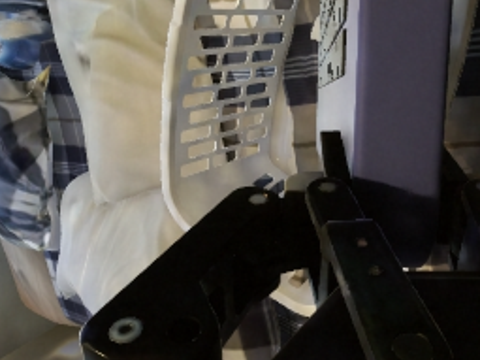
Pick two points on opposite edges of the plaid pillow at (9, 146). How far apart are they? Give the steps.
Physical size ≈ 57.0 cm
Edge pixels: (4, 75), (16, 244)
Size in the image = sqrt((16 - 4)^2 + (244 - 75)^2) = 169 px
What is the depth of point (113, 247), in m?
1.11
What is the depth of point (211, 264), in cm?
9.8
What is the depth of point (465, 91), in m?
0.73
